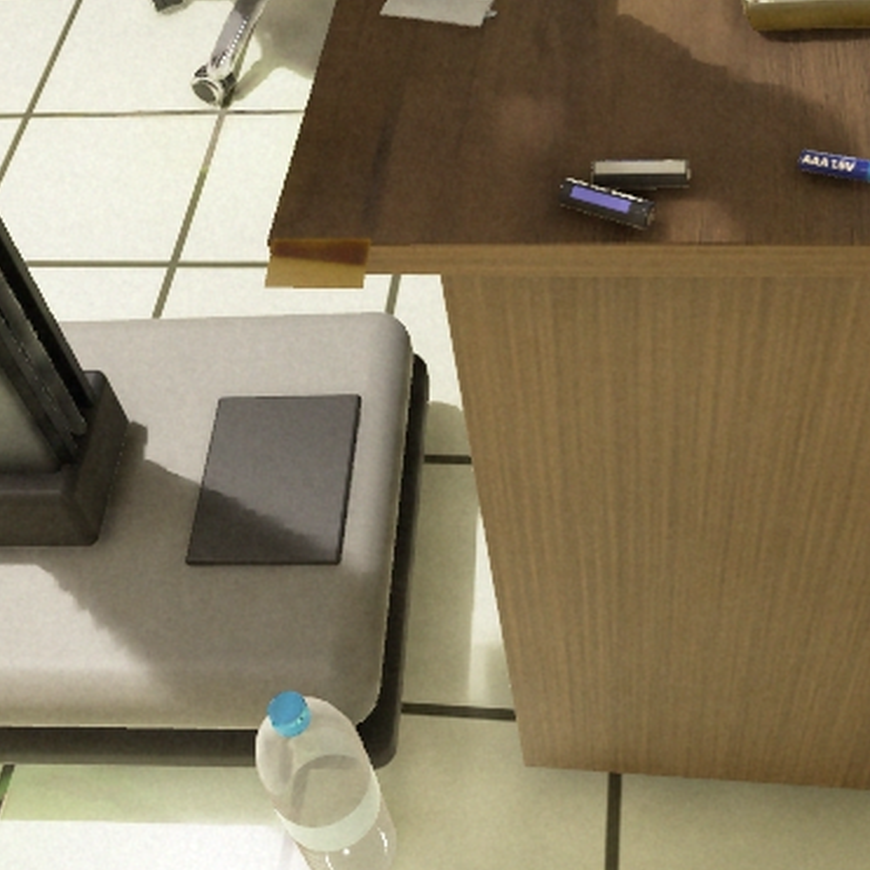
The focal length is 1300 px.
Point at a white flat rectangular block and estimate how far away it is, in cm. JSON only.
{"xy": [463, 10], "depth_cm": 78.5}
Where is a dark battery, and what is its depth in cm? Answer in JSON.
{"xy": [589, 200], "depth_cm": 66.5}
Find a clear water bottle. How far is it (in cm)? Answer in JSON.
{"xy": [341, 803], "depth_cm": 105.4}
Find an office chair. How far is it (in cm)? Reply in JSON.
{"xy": [219, 76], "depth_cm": 188.9}
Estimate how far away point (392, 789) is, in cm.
128.1
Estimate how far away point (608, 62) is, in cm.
74.6
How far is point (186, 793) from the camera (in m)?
1.303
